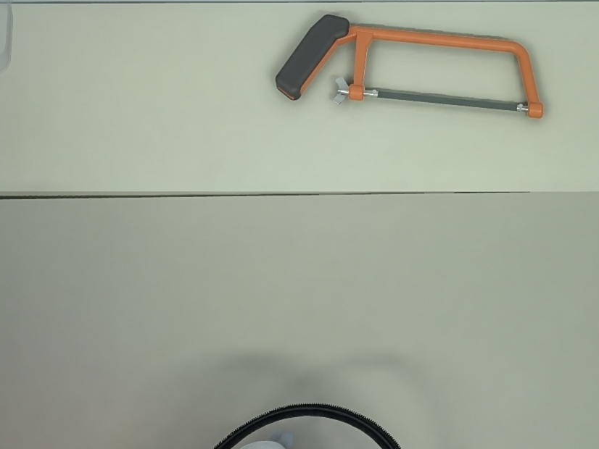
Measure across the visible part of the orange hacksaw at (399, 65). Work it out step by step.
Real size ≈ 22.9 cm
Edges: (290, 55), (534, 78)
Size in pixels = √((534 - 290)² + (78 - 55)²) = 245 px
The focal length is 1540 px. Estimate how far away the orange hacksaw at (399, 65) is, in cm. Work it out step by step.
Distance = focal length × real size / size in pixels = 1540 × 22.9 / 245 = 143.9 cm
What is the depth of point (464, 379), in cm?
133.4
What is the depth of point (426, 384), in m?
1.334
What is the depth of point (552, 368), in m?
1.334
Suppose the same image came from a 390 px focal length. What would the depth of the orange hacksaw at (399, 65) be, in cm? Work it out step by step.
Distance = focal length × real size / size in pixels = 390 × 22.9 / 245 = 36.5 cm
